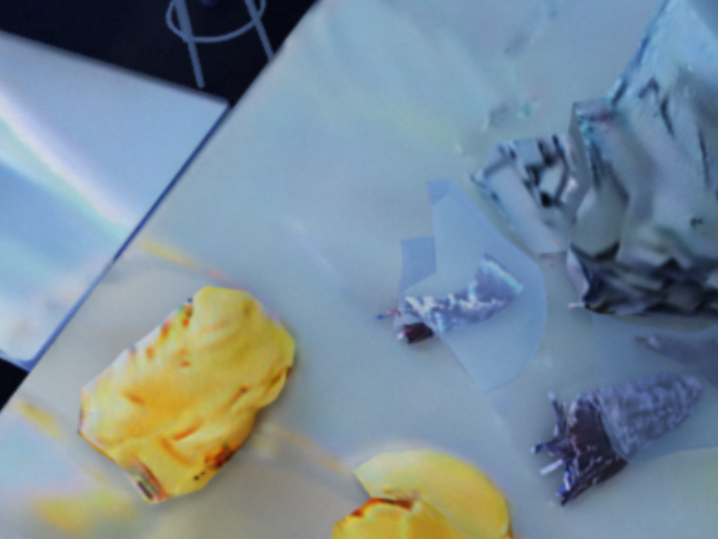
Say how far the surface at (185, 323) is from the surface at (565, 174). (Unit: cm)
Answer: about 55.1 centimetres
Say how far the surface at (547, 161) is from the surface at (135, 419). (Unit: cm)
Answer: about 64.4 centimetres
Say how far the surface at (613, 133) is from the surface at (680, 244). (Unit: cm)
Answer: about 18.8 centimetres
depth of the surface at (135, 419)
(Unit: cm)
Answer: about 87.1 centimetres
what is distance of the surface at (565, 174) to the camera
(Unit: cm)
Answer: about 103.8 centimetres
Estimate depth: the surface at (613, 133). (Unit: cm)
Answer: about 99.8 centimetres
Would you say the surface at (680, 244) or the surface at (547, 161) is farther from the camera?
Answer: the surface at (547, 161)
